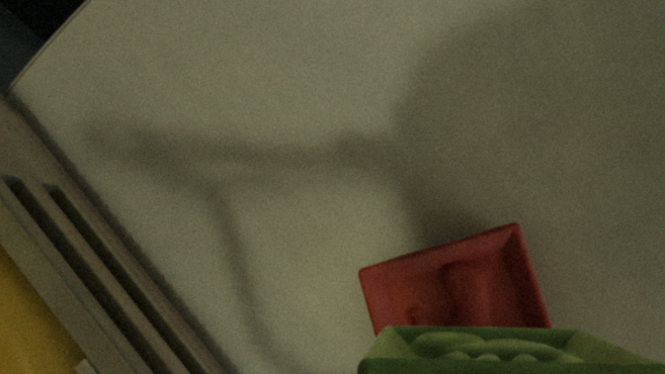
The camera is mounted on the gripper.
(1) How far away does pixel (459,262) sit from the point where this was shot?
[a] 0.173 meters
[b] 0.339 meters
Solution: [a]
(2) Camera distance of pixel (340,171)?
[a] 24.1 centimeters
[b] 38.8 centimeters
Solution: [a]
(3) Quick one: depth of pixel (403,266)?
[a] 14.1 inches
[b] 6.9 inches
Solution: [b]
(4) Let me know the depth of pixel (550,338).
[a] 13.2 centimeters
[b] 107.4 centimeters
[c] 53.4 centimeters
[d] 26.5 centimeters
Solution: [a]
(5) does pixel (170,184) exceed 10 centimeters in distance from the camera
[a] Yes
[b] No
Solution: [a]
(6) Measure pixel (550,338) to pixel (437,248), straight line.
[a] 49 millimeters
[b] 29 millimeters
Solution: [a]
